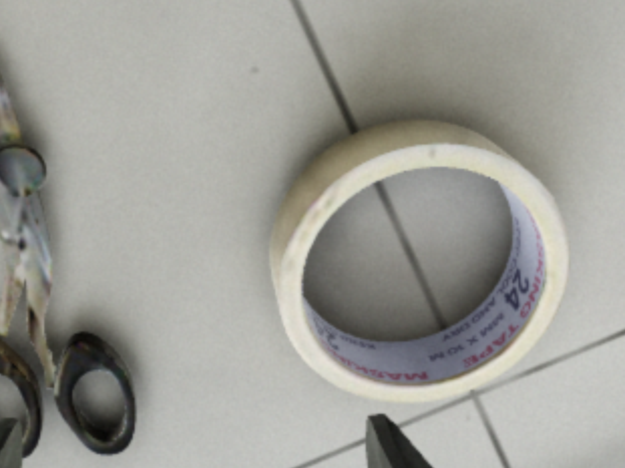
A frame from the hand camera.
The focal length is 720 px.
Distance from the claw tips to the surface at (81, 314) is estimated at 0.09 meters.
Pointing the fingers straight at the cream masking tape roll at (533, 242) calls for a shift of 0.11 meters to the right and 0.04 meters up.
The cream masking tape roll lies ahead of the gripper tips, along the gripper axis, by 0.06 meters.
I need to move sideways to line up with the surface at (581, 434), and the move is 0.15 meters to the right.
For the fingertips to be even with the surface at (581, 434), the arm must advance 0.09 meters.
